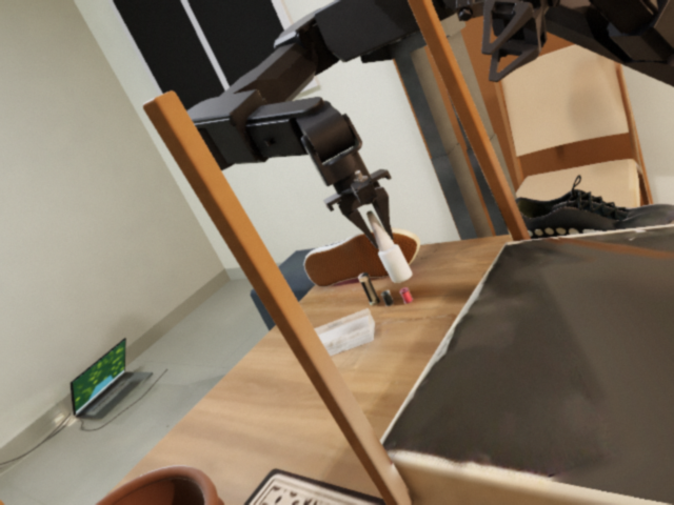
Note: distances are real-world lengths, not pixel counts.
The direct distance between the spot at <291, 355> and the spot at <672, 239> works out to 24.5 inches.
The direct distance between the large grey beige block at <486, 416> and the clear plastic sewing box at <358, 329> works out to 16.0 inches.
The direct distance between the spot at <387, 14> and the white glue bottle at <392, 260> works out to 20.0 inches.
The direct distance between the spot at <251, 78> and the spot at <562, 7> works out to 22.5 inches.
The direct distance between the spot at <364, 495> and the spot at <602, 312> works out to 13.0 inches.
